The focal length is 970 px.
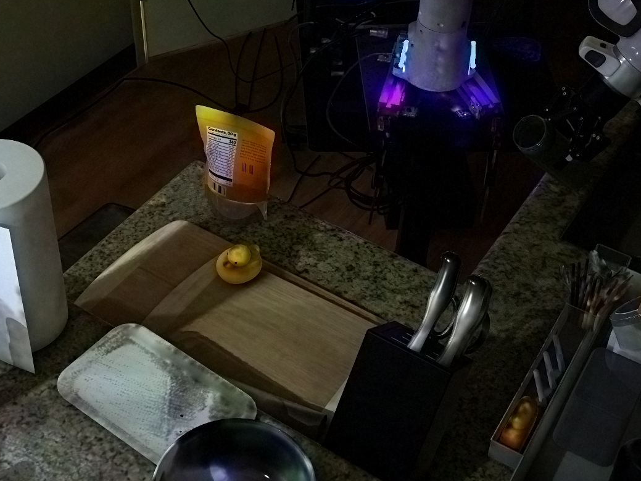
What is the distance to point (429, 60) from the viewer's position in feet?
6.838

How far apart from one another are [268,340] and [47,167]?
1830 mm

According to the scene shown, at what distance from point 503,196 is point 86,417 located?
81.26 inches

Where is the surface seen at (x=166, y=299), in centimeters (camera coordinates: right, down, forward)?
(-24.4, 9.4, 153.5)

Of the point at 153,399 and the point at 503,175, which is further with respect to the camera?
the point at 503,175

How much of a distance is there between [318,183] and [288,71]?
2.038 ft

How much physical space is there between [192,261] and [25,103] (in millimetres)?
1692

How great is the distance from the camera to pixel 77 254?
1920mm

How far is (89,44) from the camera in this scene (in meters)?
3.225

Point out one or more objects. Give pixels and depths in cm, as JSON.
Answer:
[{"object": "white tray", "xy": [125, 397], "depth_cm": 129.7}, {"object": "paper towel roll", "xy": [0, 257], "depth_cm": 117.1}, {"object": "orange pouch", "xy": [229, 153], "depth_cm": 165.3}]

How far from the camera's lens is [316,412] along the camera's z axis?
1.348 meters

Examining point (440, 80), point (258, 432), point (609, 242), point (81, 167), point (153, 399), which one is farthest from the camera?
point (81, 167)

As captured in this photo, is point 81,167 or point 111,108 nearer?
point 81,167

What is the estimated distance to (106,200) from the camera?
2992mm

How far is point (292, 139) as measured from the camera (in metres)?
3.133

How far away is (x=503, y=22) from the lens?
8.059 ft

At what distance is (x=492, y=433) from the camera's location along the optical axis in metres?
1.426

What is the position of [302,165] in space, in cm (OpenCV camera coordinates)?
(-5.8, -24.6, 315.7)
